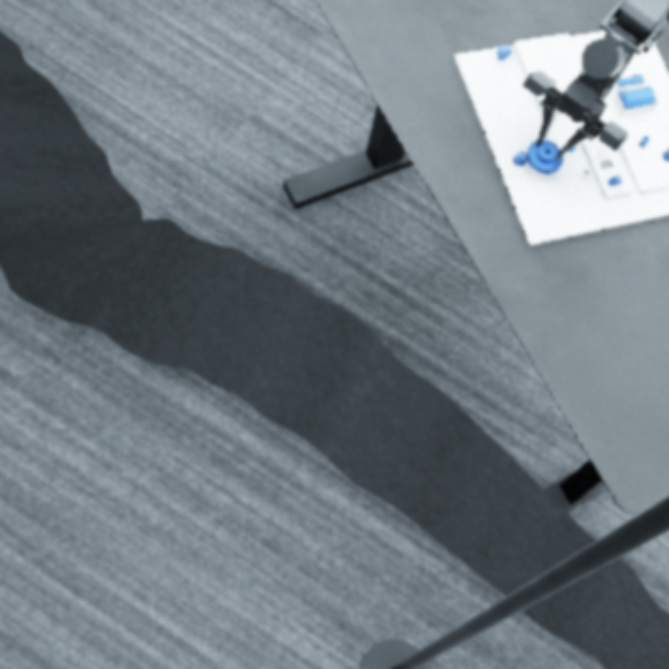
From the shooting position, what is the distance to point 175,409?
226.8 centimetres

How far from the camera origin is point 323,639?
6.901 feet

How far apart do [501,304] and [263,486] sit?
82.6cm

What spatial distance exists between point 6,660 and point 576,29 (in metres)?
1.62

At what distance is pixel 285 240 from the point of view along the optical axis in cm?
246.3

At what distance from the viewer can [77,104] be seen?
2.55m

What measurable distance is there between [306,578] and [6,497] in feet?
2.10

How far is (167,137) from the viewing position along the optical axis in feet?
8.33

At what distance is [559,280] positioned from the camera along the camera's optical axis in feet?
5.39

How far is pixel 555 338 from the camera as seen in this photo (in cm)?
160.1

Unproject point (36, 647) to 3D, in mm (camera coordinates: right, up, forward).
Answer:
(-583, -616, 2046)

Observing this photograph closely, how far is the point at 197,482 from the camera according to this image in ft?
7.25

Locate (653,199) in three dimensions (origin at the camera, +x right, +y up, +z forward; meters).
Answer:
(0.544, 0.231, 1.718)

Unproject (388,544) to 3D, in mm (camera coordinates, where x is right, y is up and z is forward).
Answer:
(118, -454, 2196)

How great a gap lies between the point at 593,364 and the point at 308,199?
1.07 metres

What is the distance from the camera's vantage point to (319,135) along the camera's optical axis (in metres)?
2.59
